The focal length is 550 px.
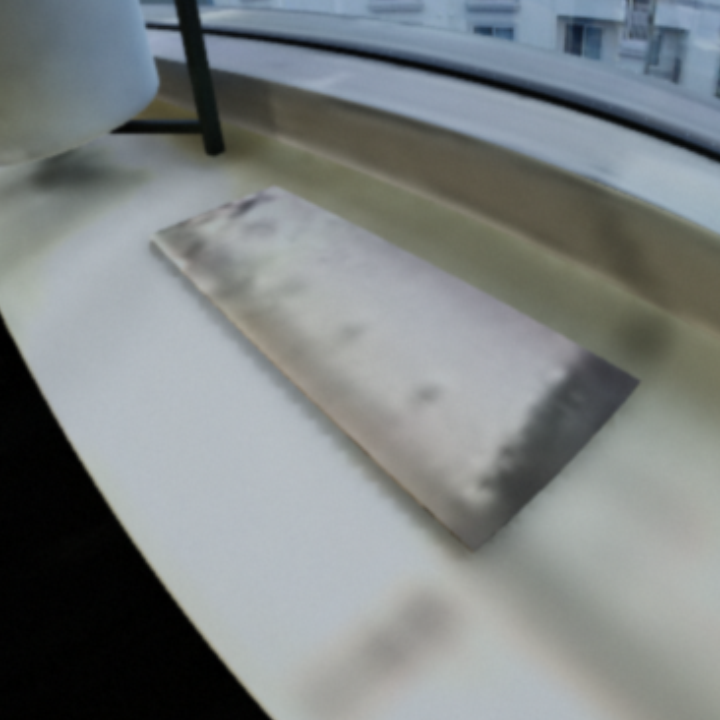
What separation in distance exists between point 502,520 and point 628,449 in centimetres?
3.4

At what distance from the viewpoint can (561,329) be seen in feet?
0.441

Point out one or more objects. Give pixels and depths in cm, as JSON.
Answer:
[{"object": "potted green plant", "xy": [2, 38], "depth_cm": 13.6}, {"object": "flat rectangular slab", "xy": [296, 266], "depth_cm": 15.3}]

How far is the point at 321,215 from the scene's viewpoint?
171mm

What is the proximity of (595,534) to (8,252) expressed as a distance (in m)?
0.205

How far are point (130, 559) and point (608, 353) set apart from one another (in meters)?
0.983

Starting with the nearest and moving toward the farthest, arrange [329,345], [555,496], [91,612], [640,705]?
1. [640,705]
2. [555,496]
3. [329,345]
4. [91,612]

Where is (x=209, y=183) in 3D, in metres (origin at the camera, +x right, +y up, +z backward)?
(-0.057, 0.067, -0.196)

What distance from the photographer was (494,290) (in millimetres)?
146

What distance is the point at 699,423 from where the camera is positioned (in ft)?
0.365

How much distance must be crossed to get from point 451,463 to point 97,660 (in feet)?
3.085

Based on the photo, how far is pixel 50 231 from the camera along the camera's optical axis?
0.181 meters

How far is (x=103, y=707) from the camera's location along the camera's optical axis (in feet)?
2.335

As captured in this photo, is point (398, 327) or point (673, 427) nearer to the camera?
point (673, 427)

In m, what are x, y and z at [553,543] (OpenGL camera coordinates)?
(0.037, -0.035, -0.097)

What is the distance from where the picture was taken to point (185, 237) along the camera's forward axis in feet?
0.549

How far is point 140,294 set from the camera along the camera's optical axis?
152 millimetres

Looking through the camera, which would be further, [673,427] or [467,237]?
[467,237]
